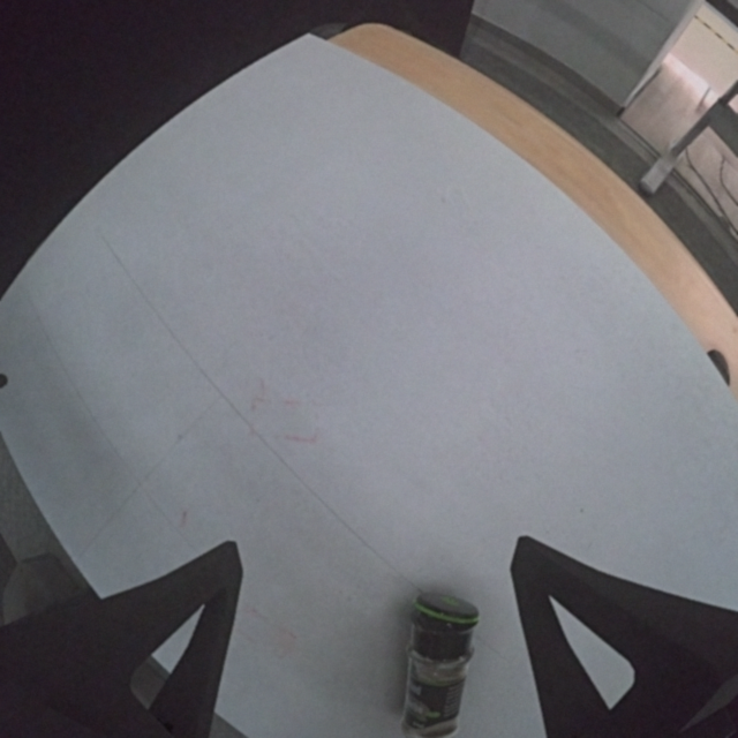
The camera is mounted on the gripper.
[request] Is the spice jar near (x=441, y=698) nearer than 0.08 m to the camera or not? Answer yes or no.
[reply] no
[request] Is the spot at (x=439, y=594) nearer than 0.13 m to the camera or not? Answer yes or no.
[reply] no
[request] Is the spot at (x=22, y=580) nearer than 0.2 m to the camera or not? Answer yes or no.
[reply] no
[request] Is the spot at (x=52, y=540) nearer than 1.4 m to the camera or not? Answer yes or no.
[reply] yes
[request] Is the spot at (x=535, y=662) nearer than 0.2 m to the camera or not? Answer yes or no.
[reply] yes
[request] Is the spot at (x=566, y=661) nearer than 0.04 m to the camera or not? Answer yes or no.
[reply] no
